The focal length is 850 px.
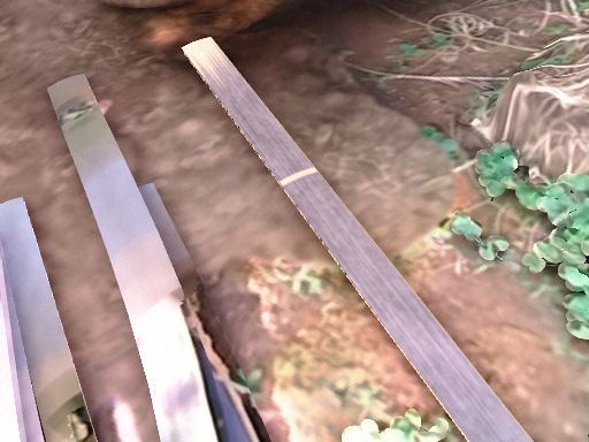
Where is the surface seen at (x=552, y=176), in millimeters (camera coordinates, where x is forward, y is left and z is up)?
(534, -161, 28)

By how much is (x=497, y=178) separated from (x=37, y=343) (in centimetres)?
29.8

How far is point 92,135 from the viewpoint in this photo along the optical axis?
634 millimetres

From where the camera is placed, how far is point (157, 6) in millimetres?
796

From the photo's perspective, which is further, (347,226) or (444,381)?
(347,226)

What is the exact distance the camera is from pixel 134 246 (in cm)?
52.2

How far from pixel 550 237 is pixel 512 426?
0.13 m

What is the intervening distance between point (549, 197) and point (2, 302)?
33.2cm

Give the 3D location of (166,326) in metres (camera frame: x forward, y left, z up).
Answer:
(0.466, 0.070, -0.057)

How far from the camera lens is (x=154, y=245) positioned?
0.52 m

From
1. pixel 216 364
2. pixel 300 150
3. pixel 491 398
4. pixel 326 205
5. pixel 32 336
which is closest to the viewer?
pixel 491 398

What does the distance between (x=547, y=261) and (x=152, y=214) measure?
0.830ft

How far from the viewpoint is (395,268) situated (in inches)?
19.51

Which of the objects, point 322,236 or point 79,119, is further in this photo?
point 79,119

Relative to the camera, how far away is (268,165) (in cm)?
58.0

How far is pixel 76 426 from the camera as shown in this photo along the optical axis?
0.44 metres

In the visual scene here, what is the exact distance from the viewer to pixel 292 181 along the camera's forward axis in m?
0.56
